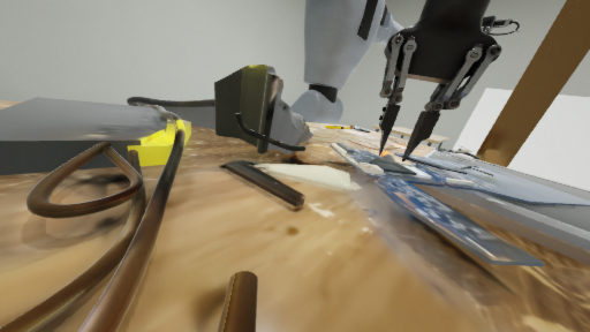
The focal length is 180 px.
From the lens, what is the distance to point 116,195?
0.228 ft

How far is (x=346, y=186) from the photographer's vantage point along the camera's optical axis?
0.145 metres

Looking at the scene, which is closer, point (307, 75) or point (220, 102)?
point (220, 102)

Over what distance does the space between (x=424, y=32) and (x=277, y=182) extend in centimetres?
19.6

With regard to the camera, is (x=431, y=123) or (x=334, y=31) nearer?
(x=431, y=123)

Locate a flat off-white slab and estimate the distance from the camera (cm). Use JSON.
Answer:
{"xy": [328, 179], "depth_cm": 15.1}

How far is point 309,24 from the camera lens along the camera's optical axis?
0.597 metres

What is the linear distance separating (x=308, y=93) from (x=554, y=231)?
2.221 feet

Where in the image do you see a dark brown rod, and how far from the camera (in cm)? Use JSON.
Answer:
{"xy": [239, 294], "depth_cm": 4.8}

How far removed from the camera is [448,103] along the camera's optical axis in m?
0.175

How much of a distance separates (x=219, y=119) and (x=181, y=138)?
8.8cm

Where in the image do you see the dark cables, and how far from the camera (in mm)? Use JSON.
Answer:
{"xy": [115, 303], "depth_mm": 40}

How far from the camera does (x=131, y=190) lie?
0.075 m

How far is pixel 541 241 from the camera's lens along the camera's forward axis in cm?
12.1

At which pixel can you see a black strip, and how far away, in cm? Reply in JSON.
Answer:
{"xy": [279, 188], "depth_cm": 11.6}

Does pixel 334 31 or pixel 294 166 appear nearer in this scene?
pixel 294 166

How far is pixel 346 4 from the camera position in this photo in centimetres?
52.5

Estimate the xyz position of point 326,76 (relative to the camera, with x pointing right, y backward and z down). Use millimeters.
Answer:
(117, -650, -329)

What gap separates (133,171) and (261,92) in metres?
0.126

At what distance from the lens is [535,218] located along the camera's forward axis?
128 mm

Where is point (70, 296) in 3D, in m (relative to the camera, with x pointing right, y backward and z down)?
(-0.056, -0.044, 0.033)

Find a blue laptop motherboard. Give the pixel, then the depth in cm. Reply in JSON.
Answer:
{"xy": [388, 180], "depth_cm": 13.2}
